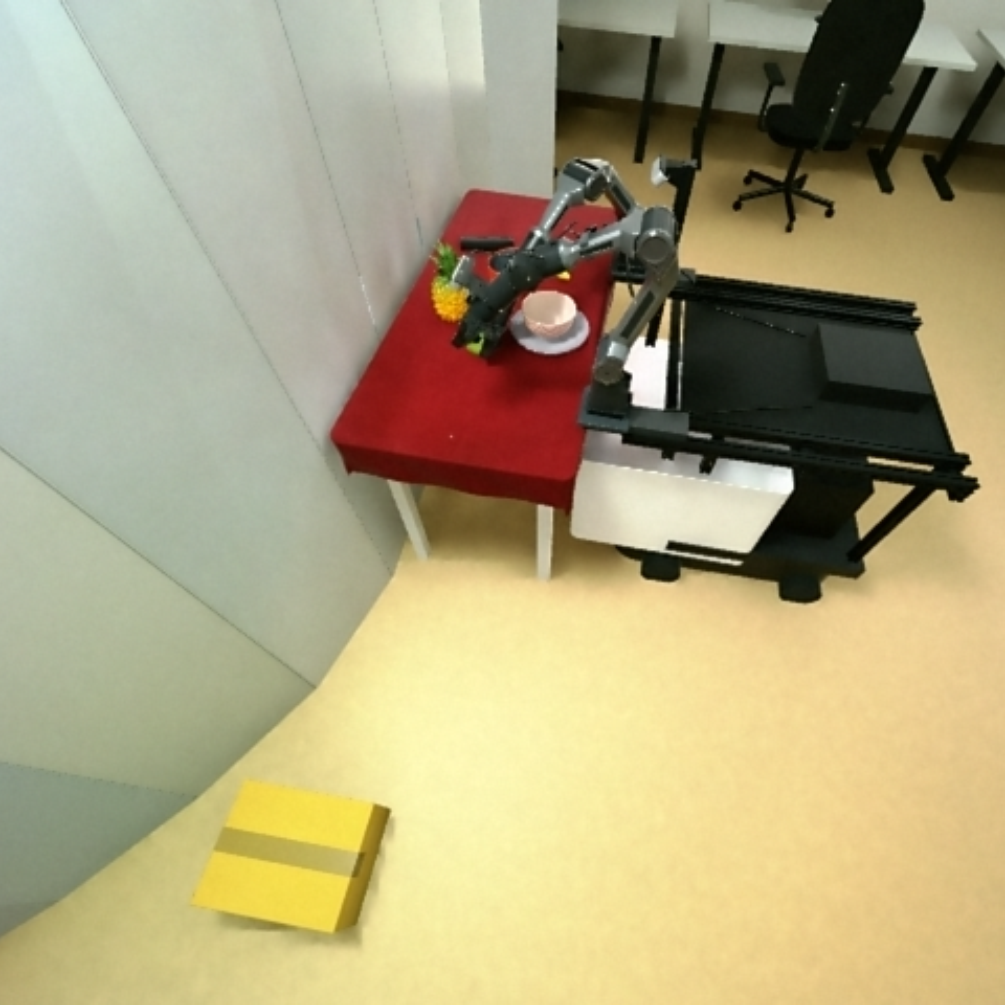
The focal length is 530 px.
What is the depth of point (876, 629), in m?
1.862
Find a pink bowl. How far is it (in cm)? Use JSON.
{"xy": [537, 313], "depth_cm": 150.0}
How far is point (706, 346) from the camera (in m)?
1.504
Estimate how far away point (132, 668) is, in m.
1.051
